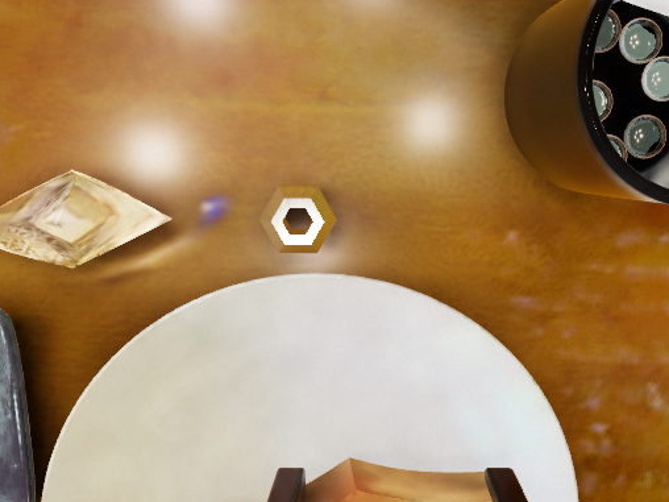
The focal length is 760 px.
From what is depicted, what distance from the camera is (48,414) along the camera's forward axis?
32.4 centimetres

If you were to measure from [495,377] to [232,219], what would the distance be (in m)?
0.126

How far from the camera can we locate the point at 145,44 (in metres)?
0.307

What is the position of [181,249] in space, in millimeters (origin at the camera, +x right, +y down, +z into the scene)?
(-63, 0, 317)

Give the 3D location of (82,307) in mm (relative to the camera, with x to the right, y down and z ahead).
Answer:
(-104, 24, 318)

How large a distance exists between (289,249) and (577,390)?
0.143m

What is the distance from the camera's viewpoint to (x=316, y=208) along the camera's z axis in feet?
0.953

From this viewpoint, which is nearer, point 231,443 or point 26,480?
point 26,480

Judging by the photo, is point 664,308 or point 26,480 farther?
point 664,308

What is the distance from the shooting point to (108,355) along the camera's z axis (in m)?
0.321

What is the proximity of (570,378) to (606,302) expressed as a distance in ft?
0.121

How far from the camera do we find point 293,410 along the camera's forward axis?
1.055 ft

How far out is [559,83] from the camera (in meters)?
0.237

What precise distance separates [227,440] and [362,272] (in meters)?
0.092

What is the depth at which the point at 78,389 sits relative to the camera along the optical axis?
0.323 m

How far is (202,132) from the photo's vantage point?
31.1 centimetres
